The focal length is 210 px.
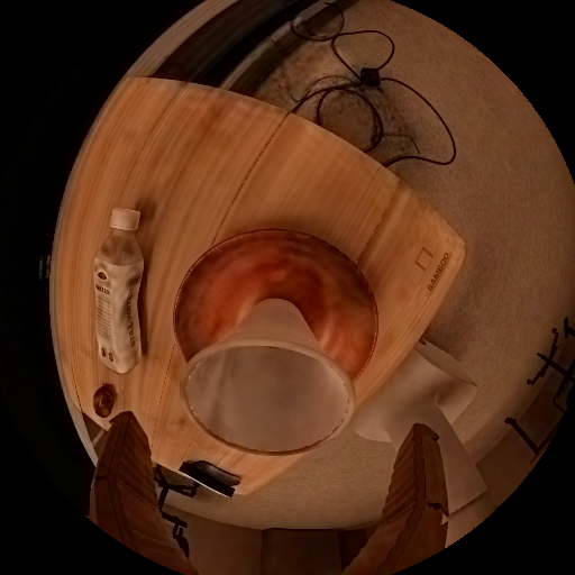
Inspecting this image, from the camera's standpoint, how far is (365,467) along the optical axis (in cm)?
104.4

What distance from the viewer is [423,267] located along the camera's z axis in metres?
0.226

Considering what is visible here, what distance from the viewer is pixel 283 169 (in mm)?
198

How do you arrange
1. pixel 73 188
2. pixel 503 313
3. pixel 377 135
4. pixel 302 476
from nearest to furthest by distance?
1. pixel 73 188
2. pixel 377 135
3. pixel 503 313
4. pixel 302 476

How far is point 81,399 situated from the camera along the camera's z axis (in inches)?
12.14

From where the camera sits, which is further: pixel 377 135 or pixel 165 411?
pixel 377 135

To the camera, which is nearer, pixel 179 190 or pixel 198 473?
pixel 179 190

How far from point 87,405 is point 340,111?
119.5 centimetres

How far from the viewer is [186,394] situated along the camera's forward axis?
0.106m

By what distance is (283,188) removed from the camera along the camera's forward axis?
0.667 feet

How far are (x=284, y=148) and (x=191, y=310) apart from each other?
198mm

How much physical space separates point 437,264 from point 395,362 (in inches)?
5.80

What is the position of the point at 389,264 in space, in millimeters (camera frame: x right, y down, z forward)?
(118, -27, 225)

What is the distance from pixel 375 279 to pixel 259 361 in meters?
0.158

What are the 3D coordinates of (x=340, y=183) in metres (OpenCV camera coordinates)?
(0.057, -0.111, 0.202)

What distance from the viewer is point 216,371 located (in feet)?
0.479

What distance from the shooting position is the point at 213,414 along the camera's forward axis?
0.416 ft

